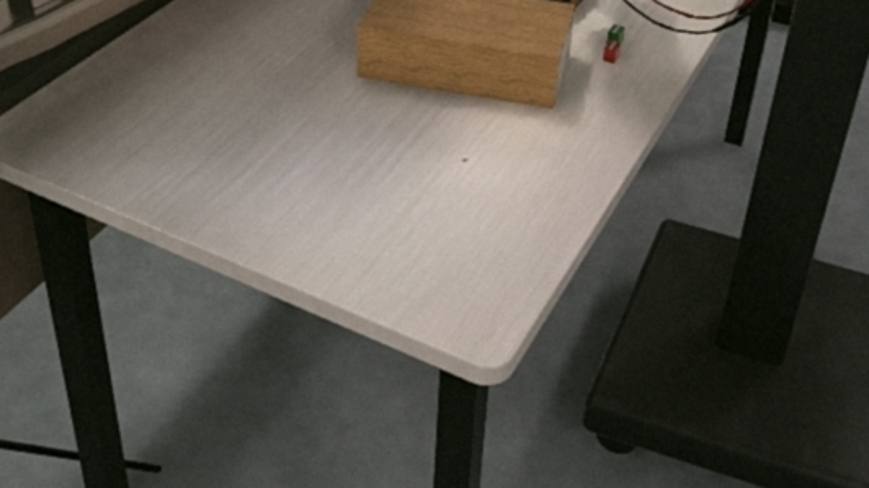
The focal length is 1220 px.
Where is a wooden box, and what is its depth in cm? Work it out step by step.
Position in the image: (445, 39)
Endpoints: (359, 23), (568, 57)
Size in pixels = sqrt((568 - 359)^2 + (57 - 23)^2) = 212 px
Real size ≈ 27.8 cm
Depth = focal length * real size / size in pixels = 1220 * 27.8 / 212 = 160.0 cm
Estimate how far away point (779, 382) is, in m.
2.059
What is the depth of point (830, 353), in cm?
212.6
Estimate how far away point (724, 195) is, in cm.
271.6
